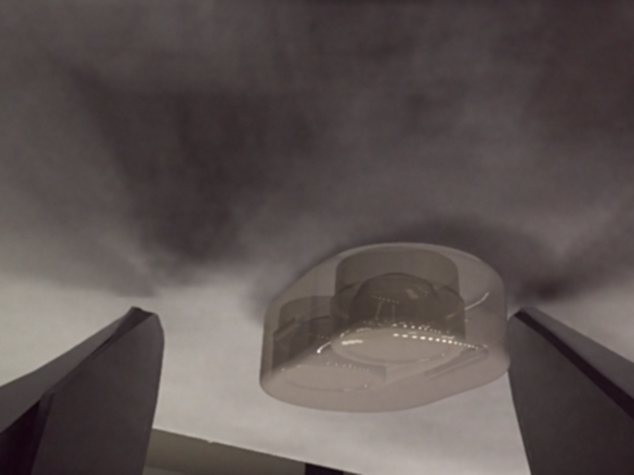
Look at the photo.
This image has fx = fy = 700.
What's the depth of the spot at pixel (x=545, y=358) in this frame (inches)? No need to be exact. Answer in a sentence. The range from the camera to the spot at pixel (x=545, y=358) is 5 inches.
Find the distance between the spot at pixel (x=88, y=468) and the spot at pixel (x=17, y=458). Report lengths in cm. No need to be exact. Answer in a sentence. The actual distance between the spot at pixel (x=88, y=468) and the spot at pixel (x=17, y=458) is close to 2 centimeters.
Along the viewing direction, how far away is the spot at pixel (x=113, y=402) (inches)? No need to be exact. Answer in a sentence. Along the camera's viewing axis, the spot at pixel (x=113, y=402) is 5 inches out.
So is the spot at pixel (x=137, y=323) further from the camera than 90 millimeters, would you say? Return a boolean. True
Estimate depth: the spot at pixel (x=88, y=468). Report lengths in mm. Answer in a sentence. Relative to the camera, the spot at pixel (x=88, y=468) sits at a depth of 106 millimeters.
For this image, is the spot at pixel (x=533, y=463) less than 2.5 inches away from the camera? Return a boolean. False
